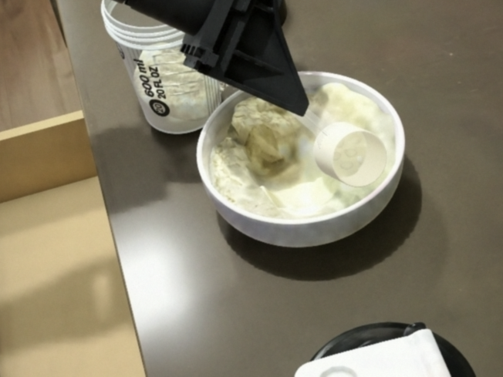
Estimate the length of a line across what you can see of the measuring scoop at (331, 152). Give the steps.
True size ≈ 4.3 cm
Endpoints: (323, 172), (344, 121)
Apparent size = sqrt((344 - 323)^2 + (172 - 121)^2) = 55 px
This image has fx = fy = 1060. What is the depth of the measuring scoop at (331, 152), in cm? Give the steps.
Depth = focal length * true size / apparent size = 1060 * 4.3 / 55 = 82.9 cm
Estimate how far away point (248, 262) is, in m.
0.843
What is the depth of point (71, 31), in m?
1.048
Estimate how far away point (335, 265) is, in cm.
83.6
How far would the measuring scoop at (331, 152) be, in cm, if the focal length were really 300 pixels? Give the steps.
Depth = focal length * true size / apparent size = 300 * 4.3 / 55 = 23.5 cm
